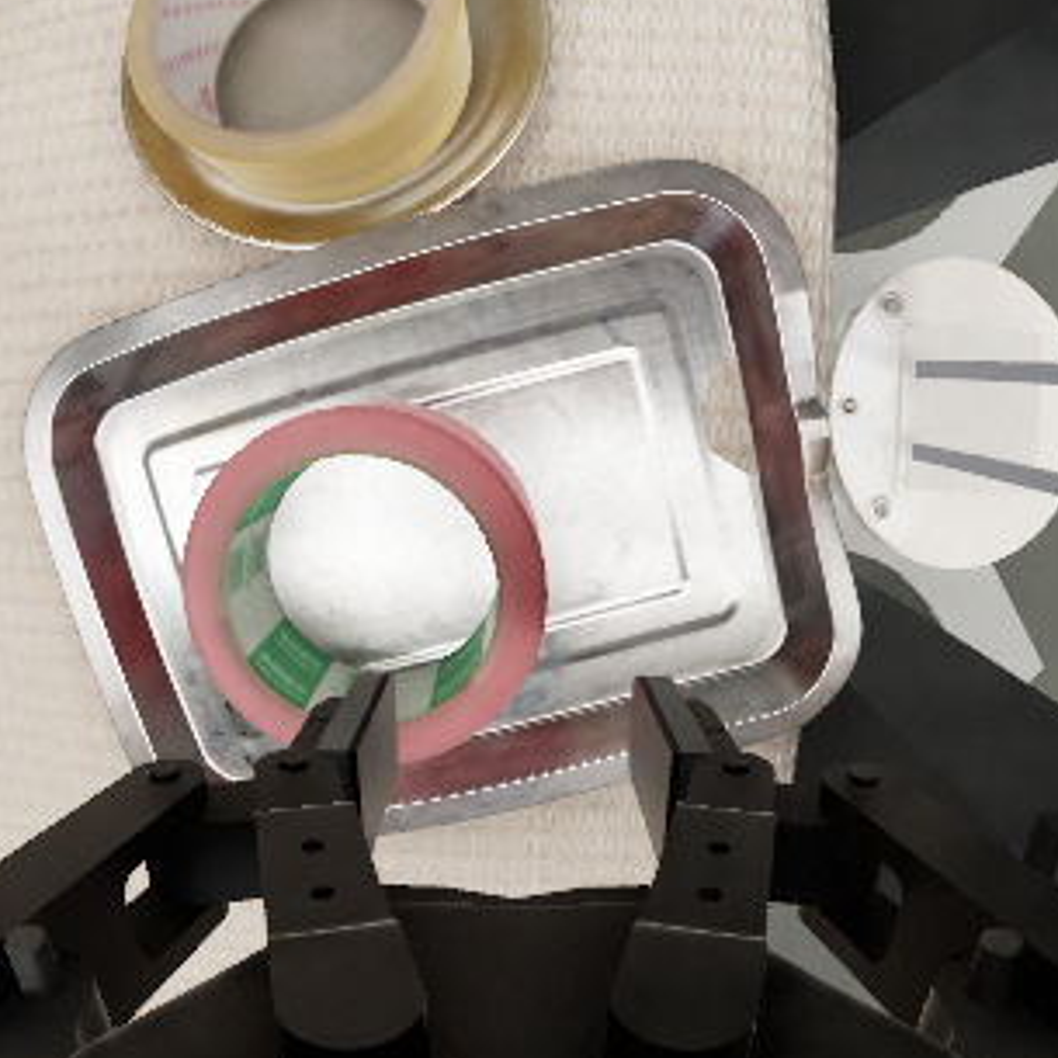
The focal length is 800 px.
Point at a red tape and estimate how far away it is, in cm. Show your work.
Position in the image: (227, 535)
Opposite edges: (184, 548), (547, 603)
Apparent size = sqrt((547 - 184)**2 + (603 - 548)**2) = 367 px
True size ~ 10.0 cm
Depth = focal length * true size / apparent size = 800 * 10.0 / 367 = 21.8 cm
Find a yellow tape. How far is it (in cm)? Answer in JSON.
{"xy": [175, 12], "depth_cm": 17.5}
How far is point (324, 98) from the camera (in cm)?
22.1
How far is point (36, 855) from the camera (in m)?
0.080
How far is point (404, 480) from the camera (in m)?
0.249
